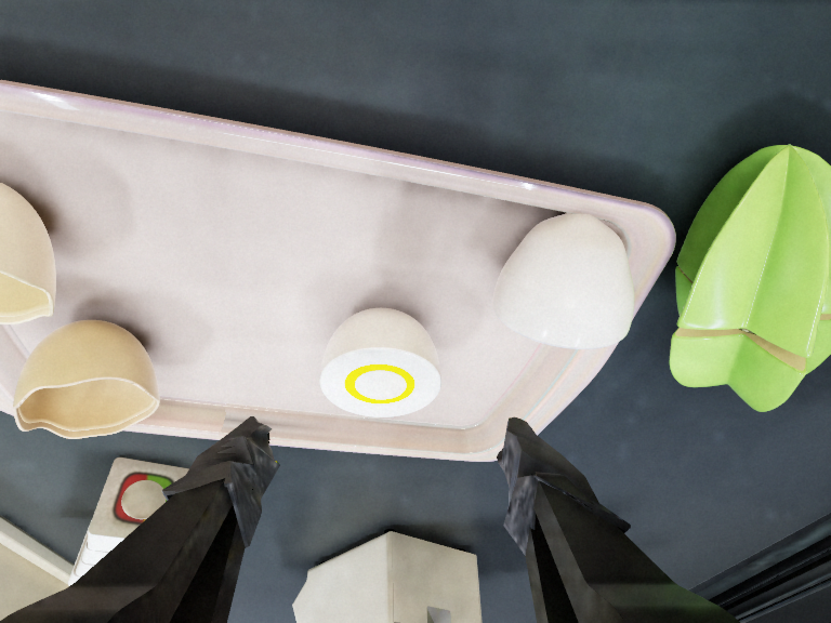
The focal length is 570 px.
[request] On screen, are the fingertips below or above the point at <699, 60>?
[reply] below
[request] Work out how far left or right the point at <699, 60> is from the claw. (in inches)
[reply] right: 2.9 in
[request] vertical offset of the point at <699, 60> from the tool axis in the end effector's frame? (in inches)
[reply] up: 3.4 in
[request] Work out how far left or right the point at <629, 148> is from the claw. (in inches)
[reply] right: 2.5 in
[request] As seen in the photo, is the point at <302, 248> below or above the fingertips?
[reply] above
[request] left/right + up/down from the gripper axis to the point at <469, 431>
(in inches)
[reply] right: 1.2 in, then down: 2.8 in
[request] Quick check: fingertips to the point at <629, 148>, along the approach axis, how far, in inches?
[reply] about 1.5 in
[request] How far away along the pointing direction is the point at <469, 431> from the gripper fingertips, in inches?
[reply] about 2.9 in
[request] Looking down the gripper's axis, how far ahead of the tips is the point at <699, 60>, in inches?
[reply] about 1.2 in
